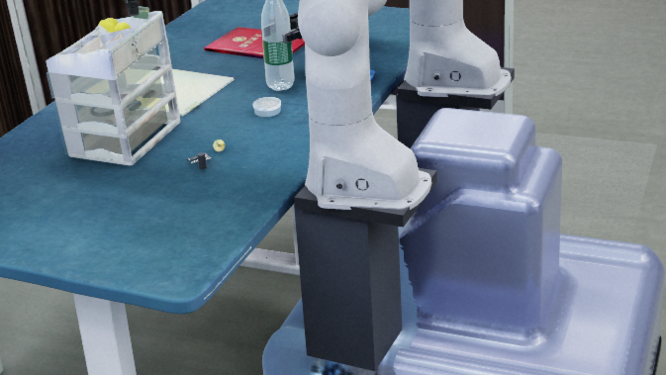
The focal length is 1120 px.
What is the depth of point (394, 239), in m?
2.072
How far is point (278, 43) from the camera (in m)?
2.388
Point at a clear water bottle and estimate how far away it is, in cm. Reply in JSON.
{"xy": [278, 50], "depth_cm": 239.6}
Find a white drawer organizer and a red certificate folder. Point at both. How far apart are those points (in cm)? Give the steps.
White drawer organizer: pixel (84, 112), depth ≈ 217.2 cm
Red certificate folder: pixel (251, 45), depth ≈ 269.4 cm
Difference in the image plane ≈ 35.5 cm
Depth difference = 269.4 − 217.2 = 52.2 cm
Total distance = √(difference in the image plane² + depth difference²) = √(35.5² + 52.2²) = 63.1 cm
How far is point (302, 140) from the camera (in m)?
2.213
